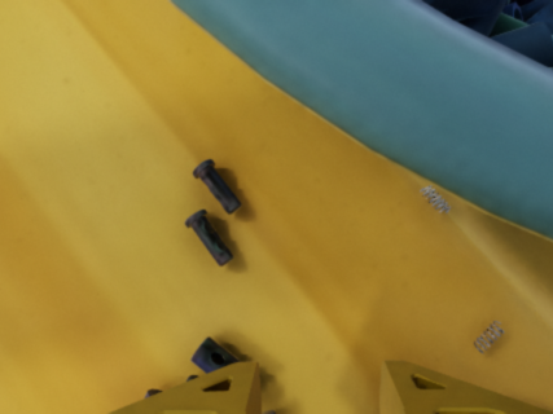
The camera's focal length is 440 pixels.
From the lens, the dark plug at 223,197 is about 5.0 inches away.
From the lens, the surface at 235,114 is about 5.4 inches away.
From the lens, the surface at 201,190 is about 5.2 inches away.
